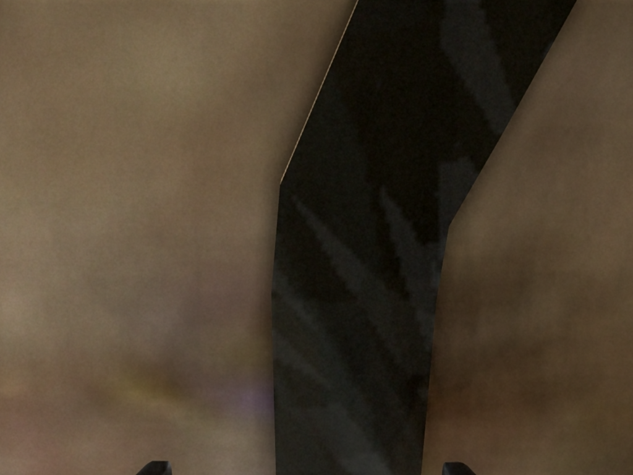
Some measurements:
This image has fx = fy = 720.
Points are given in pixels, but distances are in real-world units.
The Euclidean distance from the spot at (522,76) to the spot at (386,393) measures 4.5 centimeters.
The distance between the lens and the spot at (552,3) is 7.5 centimeters.
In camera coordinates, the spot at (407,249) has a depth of 8.8 centimeters.
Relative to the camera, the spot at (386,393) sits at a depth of 9.8 centimeters.
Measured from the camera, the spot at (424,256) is 8.9 centimeters away.
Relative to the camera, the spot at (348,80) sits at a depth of 7.9 centimeters.
